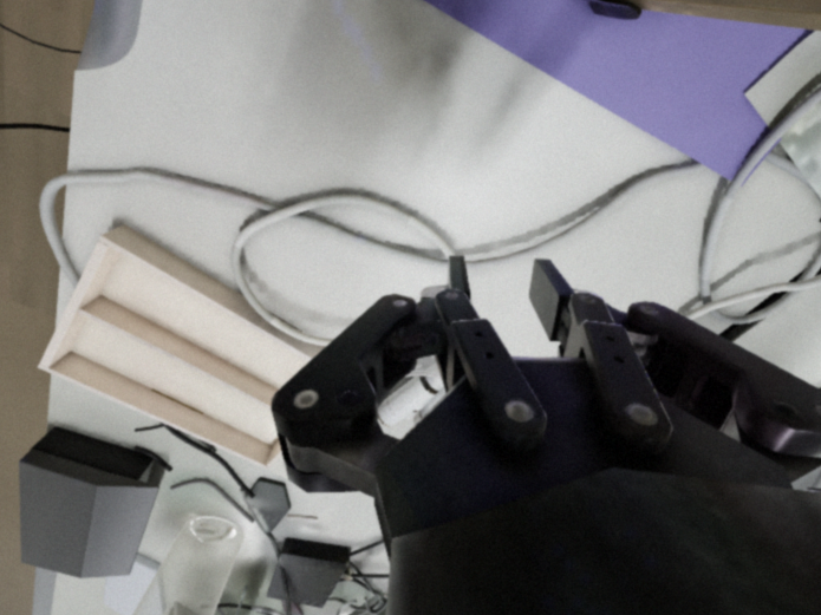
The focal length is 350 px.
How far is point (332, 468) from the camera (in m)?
0.080
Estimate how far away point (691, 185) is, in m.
0.285
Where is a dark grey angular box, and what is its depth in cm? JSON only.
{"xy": [78, 503], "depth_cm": 44.6}
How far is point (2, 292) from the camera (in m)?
1.227
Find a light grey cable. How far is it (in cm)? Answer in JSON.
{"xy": [62, 257], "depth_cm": 32.0}
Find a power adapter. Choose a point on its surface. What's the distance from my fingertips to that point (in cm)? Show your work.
Where the fingertips would meet: pixel (497, 274), depth ≈ 17.2 cm
Power adapter: pixel (319, 581), depth ≈ 61.1 cm
Forward = object depth - fingertip depth = 61.1 - 17.2 = 43.9 cm
Right of the fingertips ≈ -22.1 cm
Down from the fingertips ≈ 52.9 cm
Straight-line distance = sqrt(forward^2 + right^2 + down^2) = sqrt(43.9^2 + (-22.1)^2 + 52.9^2) = 72.2 cm
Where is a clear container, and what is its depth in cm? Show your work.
Position in the image: (206, 558)
Edges: (156, 572), (216, 609)
Size in pixels = sqrt((216 - 156)^2 + (609 - 572)^2) = 70 px
Actual size ≈ 9.9 cm
Distance = focal length * actual size / size in pixels = 350 * 9.9 / 70 = 49.5 cm
